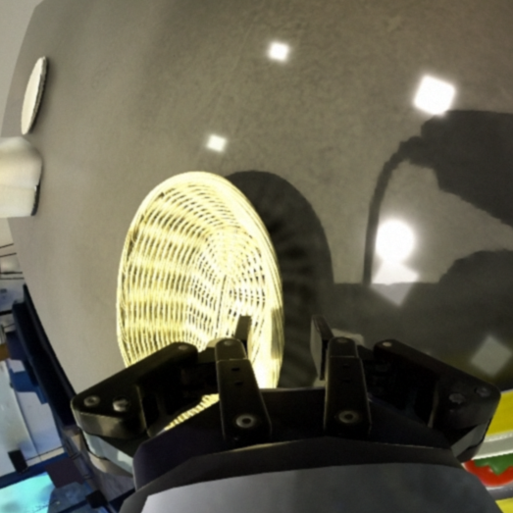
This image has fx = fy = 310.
- How far apart are the jaw tips and the pale yellow wicker basket at pixel (x=158, y=327)?
- 150 mm.
- Determine the axial distance between the fingertips and the spot at pixel (x=365, y=162).
- 17 mm.
- What lateral offset separates the spot at pixel (x=225, y=221) from the gripper's fingertips?
- Left 39 mm.
- Forward gap along the tool axis between gripper tips and the spot at pixel (x=186, y=59)?
- 113 mm.
- Tell me the sideways offset of the spot at pixel (x=186, y=59) relative to the end effector.
- Left 86 mm.
